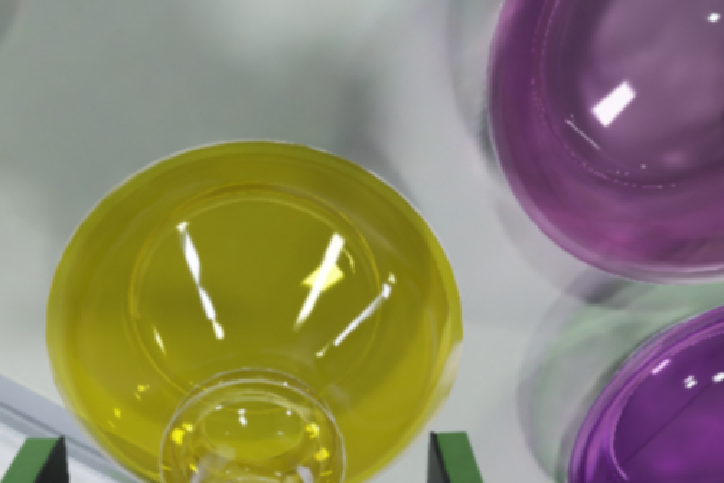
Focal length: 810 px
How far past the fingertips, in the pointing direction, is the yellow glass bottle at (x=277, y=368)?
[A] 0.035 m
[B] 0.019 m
A
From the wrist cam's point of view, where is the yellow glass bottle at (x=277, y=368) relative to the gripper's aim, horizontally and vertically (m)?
Right 0.008 m, then up 0.012 m
